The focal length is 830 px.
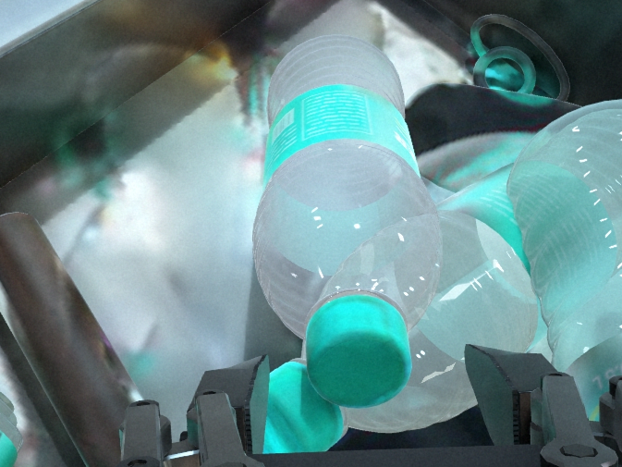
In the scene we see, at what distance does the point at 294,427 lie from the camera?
0.24 meters

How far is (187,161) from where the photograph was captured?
402 mm

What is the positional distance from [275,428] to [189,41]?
0.24 m

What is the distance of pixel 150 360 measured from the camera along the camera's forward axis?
13.49 inches

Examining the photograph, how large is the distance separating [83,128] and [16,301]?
110 mm

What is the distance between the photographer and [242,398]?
0.18 metres

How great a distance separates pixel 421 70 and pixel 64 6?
22.7cm

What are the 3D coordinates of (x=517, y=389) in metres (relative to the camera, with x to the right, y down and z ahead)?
(0.043, 0.033, 0.173)

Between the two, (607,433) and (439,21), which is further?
(439,21)

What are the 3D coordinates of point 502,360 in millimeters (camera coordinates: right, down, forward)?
(45, 30, 195)

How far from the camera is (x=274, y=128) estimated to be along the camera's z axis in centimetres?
34.4

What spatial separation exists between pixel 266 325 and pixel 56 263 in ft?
0.31

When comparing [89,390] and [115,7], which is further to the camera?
[115,7]

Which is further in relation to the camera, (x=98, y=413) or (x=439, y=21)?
(x=439, y=21)

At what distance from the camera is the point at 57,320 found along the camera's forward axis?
1.017 ft

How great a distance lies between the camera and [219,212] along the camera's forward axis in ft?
1.28

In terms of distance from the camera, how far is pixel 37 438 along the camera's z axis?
12.37 inches
